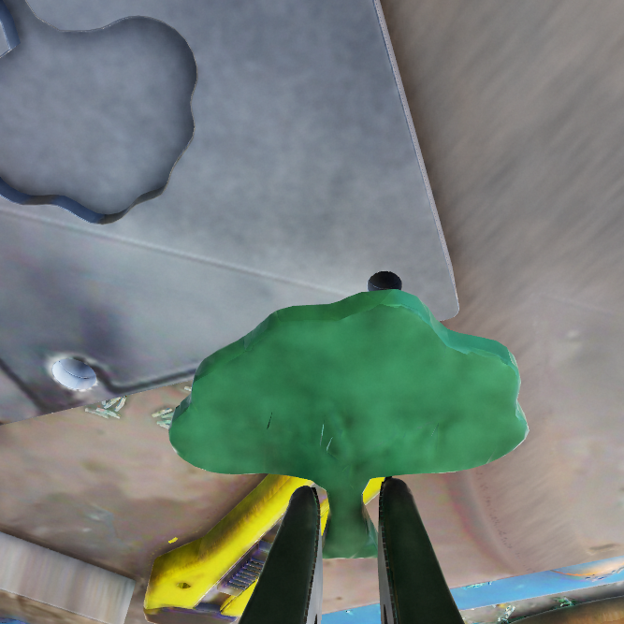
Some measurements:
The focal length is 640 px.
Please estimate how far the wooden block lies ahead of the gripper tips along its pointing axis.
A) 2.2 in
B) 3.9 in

A) 2.2 in

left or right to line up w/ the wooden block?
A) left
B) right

A) left

